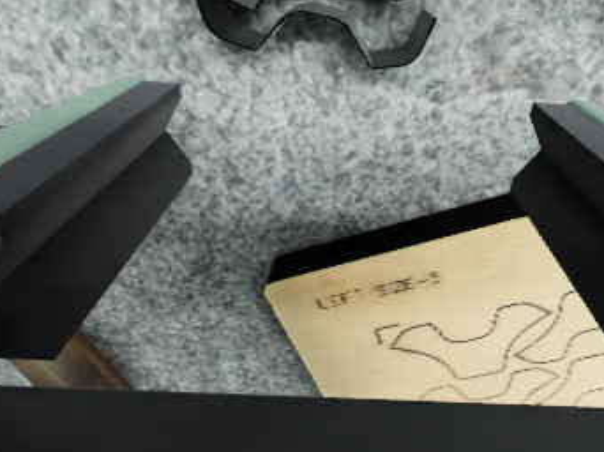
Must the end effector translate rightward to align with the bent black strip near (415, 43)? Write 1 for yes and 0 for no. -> 1
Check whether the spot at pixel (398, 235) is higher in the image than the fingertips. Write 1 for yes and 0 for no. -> 0
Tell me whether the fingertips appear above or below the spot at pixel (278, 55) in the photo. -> below
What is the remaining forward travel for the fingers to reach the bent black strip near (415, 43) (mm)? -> 31 mm
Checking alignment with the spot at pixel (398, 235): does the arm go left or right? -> right
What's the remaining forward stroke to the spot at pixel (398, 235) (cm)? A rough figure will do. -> 4 cm
